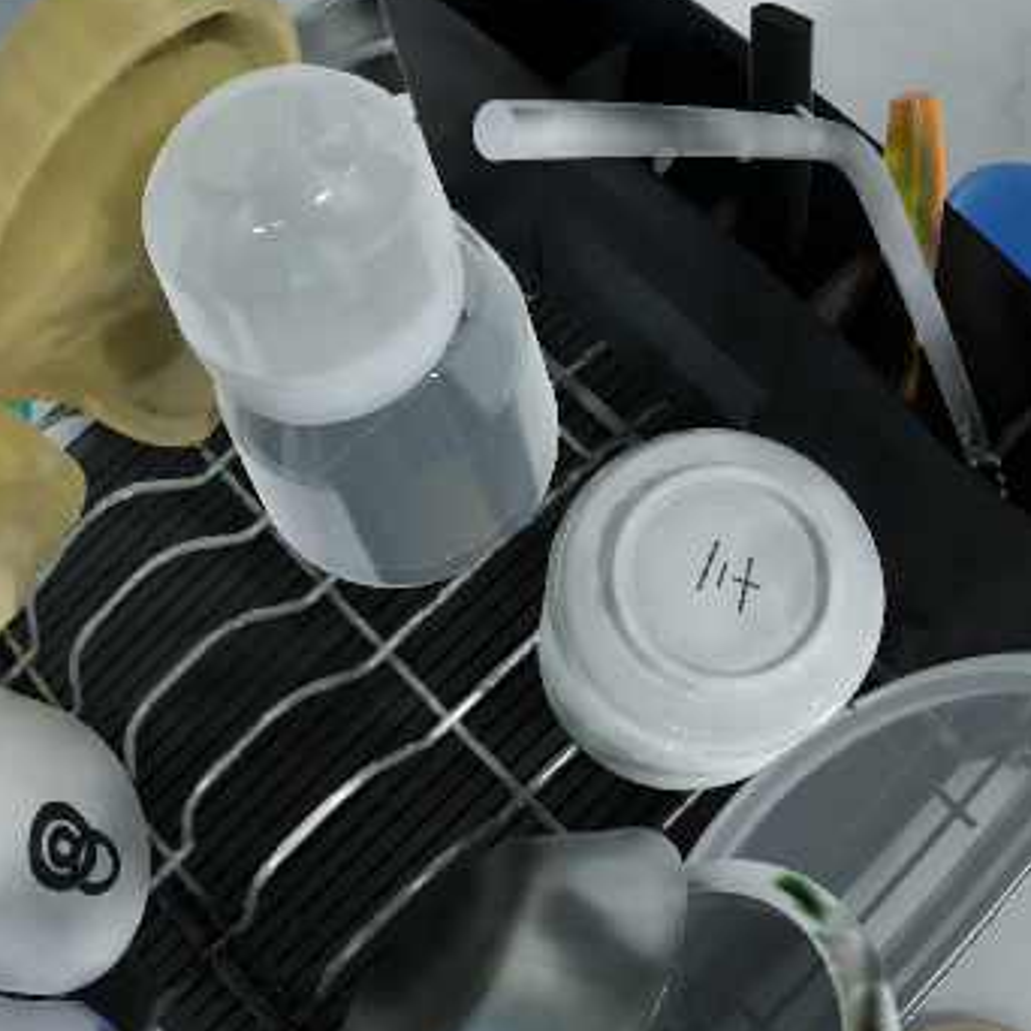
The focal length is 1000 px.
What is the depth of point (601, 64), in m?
0.243
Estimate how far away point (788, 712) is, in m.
0.216
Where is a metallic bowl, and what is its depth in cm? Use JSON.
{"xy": [471, 1023], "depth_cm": 18.9}
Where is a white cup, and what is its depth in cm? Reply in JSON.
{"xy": [691, 589], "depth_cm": 21.7}
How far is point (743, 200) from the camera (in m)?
0.232
